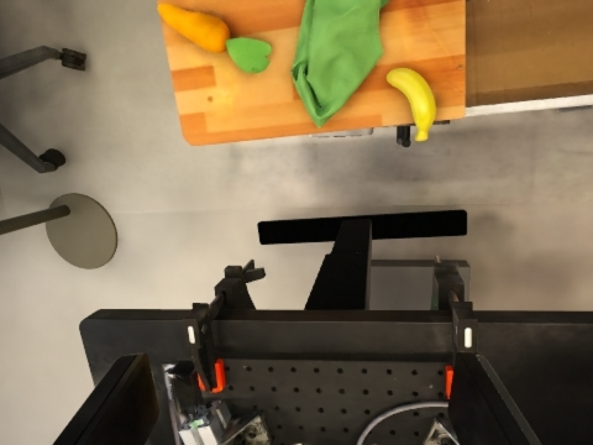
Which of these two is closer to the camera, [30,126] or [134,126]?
[134,126]

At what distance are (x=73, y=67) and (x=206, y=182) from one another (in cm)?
50.6

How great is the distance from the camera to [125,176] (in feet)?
4.018

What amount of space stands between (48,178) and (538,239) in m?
1.599

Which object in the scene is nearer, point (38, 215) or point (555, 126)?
point (555, 126)

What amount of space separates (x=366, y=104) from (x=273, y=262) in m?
0.795

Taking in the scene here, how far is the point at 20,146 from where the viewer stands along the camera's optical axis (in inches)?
45.24

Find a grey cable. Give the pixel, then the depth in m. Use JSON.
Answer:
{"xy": [409, 407], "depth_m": 0.359}

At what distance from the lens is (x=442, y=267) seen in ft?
1.295

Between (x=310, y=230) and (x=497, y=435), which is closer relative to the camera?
(x=497, y=435)

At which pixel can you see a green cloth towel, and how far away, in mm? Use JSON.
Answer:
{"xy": [335, 53], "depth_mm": 434}

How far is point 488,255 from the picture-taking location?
1029mm

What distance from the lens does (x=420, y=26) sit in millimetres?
431

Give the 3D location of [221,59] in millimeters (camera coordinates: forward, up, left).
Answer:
(495, 223, 101)

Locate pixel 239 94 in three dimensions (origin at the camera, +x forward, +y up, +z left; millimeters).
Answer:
(502, 179, 79)

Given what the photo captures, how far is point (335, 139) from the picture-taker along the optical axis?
40.99 inches

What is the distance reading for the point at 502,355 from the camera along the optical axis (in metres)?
0.343

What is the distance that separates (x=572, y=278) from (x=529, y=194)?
289mm

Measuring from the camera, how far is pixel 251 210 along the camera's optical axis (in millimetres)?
1158

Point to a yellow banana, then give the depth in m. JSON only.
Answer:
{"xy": [419, 101], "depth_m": 0.423}

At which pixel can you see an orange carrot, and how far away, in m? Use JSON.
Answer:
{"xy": [201, 27], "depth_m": 0.454}
